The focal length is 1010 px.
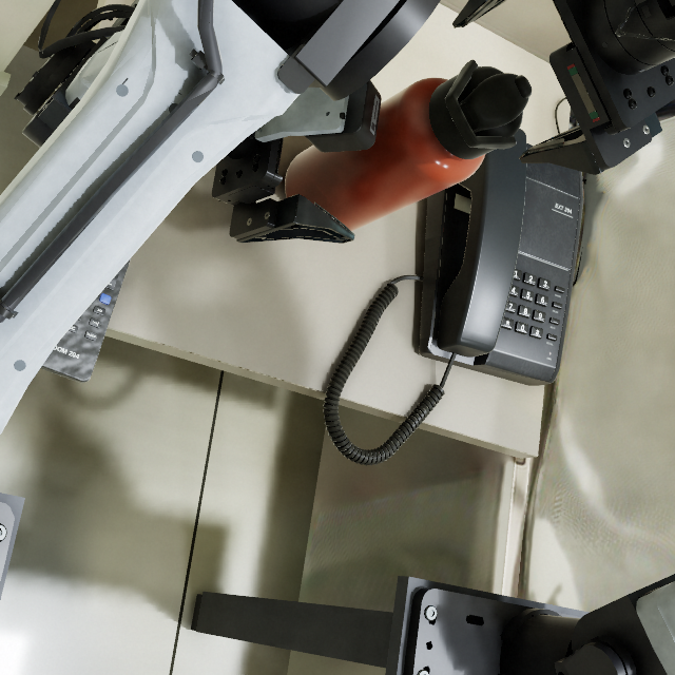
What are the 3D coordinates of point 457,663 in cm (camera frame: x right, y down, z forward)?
(7.6, 20.8, 64.2)

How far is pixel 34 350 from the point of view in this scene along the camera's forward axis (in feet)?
1.171

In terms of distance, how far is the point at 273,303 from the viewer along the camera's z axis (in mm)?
760

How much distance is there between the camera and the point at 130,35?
0.343 metres

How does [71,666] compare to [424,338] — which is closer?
[424,338]

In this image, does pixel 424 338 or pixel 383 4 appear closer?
pixel 383 4

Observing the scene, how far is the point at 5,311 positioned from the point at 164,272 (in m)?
0.376

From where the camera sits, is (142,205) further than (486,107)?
No

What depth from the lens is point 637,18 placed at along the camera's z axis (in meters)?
0.505

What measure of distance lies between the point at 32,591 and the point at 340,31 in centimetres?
79.5

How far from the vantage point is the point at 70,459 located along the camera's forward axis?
1037 mm

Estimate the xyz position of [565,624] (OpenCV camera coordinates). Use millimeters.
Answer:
(145, 182, 639)

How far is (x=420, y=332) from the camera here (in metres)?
0.824

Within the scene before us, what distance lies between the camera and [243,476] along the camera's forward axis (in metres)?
1.140

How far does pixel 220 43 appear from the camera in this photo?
34.6cm

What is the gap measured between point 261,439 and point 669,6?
0.762 meters

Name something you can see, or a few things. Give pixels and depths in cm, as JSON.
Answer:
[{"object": "telephone handset cord", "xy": [370, 455], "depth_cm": 77.8}]

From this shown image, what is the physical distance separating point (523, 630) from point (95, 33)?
45.5 centimetres
